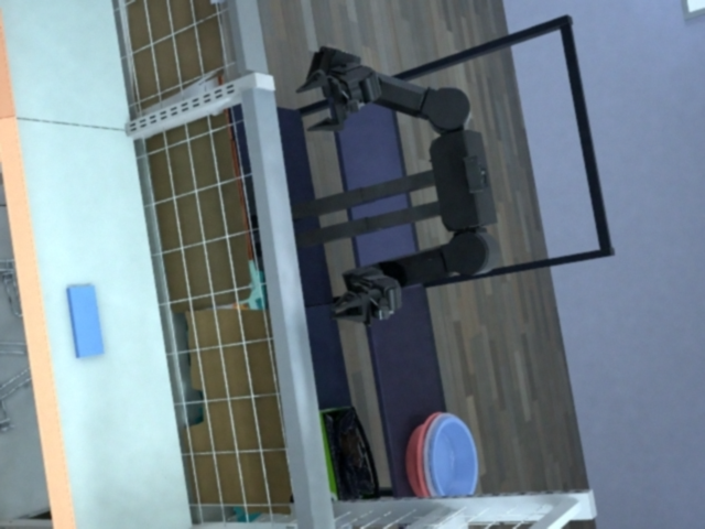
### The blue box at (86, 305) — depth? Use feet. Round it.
about 5 feet

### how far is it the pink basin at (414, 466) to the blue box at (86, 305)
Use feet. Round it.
about 6 feet

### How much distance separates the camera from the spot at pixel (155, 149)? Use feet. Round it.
about 6 feet

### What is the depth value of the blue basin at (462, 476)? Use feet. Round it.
about 11 feet

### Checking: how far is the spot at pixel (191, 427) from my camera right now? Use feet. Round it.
about 6 feet

